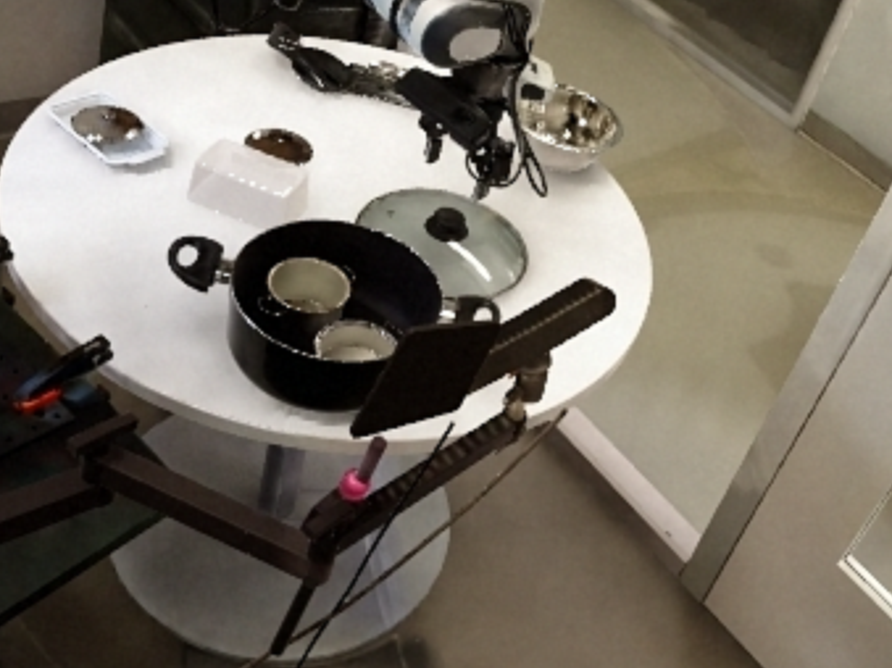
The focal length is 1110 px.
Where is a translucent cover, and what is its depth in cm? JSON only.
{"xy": [267, 182], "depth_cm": 147.2}
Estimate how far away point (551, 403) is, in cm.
138.5
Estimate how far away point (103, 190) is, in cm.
146.7
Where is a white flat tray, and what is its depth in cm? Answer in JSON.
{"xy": [59, 109], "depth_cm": 155.2}
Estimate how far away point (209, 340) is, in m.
1.309
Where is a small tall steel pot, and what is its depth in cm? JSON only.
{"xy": [298, 298], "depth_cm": 139.6}
